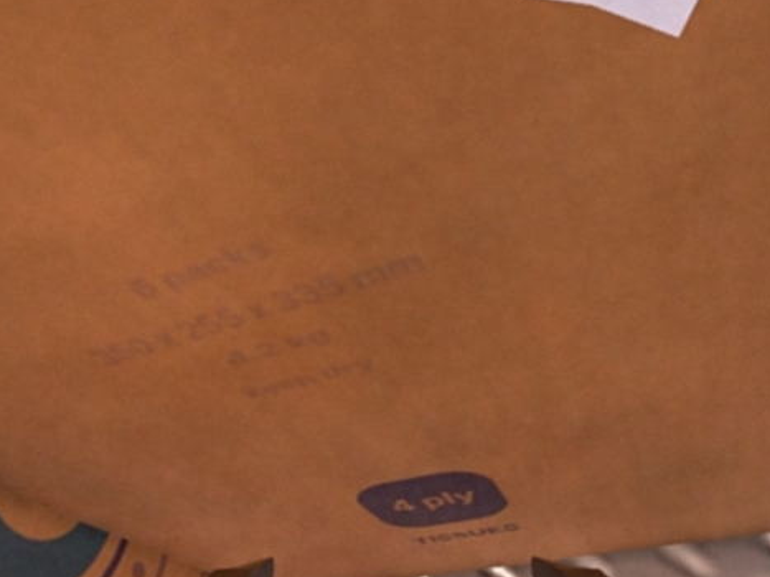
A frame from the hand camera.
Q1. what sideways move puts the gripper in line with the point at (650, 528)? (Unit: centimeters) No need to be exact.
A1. right by 10 centimeters

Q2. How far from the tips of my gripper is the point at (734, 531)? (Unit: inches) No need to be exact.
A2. 6 inches

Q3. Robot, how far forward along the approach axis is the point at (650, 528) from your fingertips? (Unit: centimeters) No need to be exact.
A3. 4 centimeters

